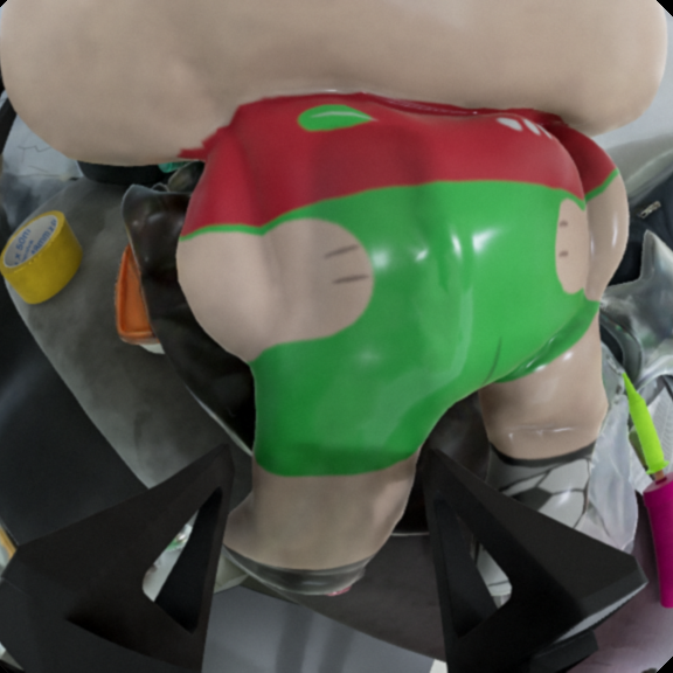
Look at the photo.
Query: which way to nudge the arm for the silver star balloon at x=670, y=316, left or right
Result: Right.
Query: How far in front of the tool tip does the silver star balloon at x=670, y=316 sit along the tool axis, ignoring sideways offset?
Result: 12.1 centimeters.
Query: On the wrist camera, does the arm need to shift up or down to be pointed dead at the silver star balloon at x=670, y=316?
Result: Up.
